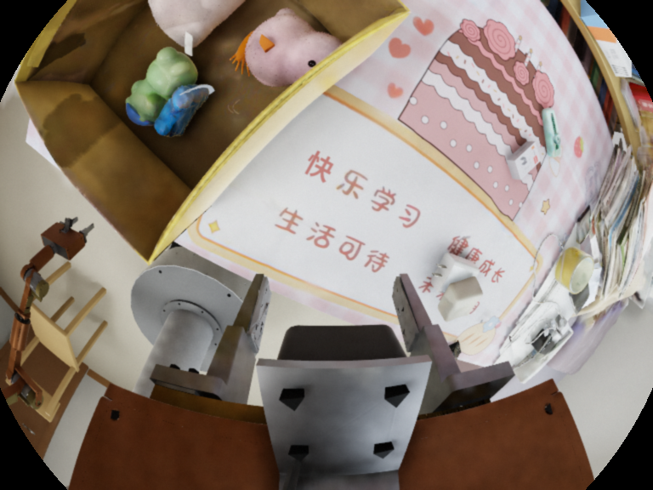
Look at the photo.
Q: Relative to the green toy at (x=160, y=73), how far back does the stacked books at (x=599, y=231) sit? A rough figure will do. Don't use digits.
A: Thirteen centimetres.
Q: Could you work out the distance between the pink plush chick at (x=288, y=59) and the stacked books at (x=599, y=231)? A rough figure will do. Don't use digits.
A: Fifty-eight centimetres.
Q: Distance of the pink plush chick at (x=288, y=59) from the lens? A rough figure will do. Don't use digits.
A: Thirteen centimetres.
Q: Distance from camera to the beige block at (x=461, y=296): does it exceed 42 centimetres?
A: No.
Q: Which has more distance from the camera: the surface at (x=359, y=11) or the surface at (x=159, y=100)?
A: The surface at (x=159, y=100).
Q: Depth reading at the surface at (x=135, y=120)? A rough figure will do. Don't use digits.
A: Fifteen centimetres.
